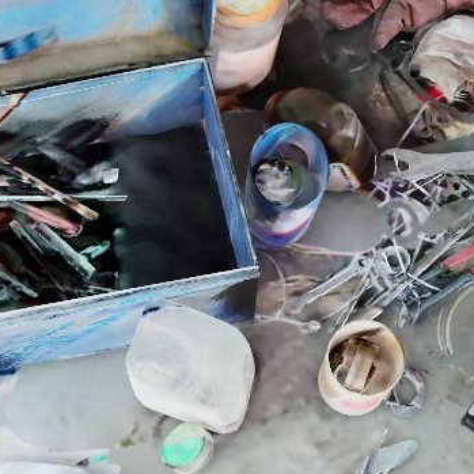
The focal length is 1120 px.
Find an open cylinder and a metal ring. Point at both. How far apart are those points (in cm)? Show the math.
Open cylinder: pixel (356, 408), depth ≈ 132.2 cm
Metal ring: pixel (416, 382), depth ≈ 136.5 cm
Difference across the image ≈ 8.6 cm
Depth difference = 136.5 - 132.2 = 4.3 cm
Total distance = √(difference across the image² + depth difference²) = √(8.6² + 4.3²) = 9.6 cm
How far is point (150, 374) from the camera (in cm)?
123.9
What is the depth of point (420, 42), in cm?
153.3
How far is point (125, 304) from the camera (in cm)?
127.5
